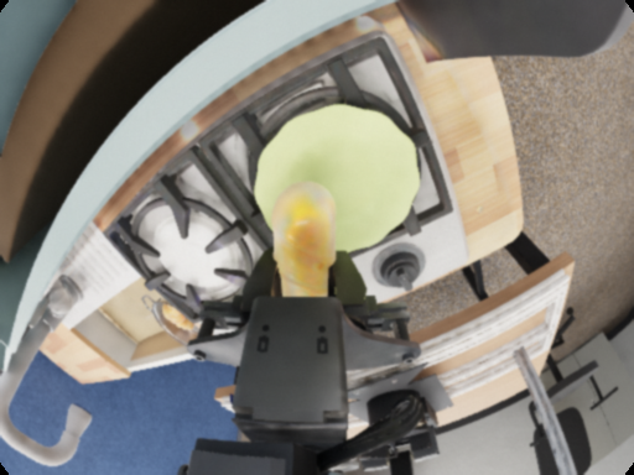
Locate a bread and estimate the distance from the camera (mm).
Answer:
[296, 231], 117 mm

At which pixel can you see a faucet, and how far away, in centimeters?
(79, 422), 19.1 centimeters

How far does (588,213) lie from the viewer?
80.3 cm

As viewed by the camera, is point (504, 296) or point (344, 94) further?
point (504, 296)

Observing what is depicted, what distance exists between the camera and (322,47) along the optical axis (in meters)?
0.144

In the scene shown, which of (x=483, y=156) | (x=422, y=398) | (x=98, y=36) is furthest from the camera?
(x=422, y=398)

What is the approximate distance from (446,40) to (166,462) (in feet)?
4.086

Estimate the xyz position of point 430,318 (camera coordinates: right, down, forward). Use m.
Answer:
(0.517, 0.370, 1.110)

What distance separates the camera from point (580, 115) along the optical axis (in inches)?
22.64

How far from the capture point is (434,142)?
168mm

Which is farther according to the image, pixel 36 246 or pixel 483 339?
pixel 483 339

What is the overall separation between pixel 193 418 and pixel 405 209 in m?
1.197

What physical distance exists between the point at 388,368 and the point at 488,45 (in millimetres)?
354

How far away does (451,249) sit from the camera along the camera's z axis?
22.0cm

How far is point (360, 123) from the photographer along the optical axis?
138 millimetres

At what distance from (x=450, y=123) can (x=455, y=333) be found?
26.2cm

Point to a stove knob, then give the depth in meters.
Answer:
(408, 264), 0.211 meters

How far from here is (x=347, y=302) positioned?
110 mm

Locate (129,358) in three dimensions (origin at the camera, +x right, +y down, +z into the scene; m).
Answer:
(-0.403, 0.259, 0.436)

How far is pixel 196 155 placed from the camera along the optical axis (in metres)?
0.162
